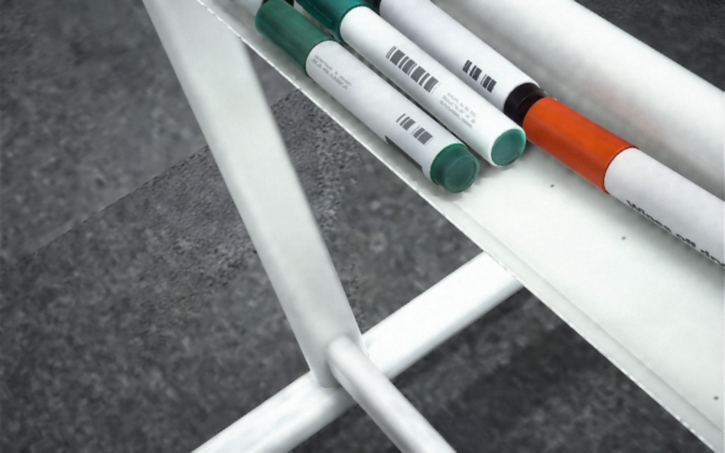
**What's nearer the camera in this picture, the red marker at pixel x=655, y=185 or the green marker at pixel x=376, y=37?**
the red marker

**What's farther from the viewpoint: point x=174, y=208 or point x=489, y=135?**
point x=174, y=208

**What depth would a depth sensor at the camera report for point x=333, y=346 (centimeters)? No need to be exact.**
123 cm

**I'd like the distance from the camera to point x=221, y=127. Use centimeters. No need to be exact.**
103 cm

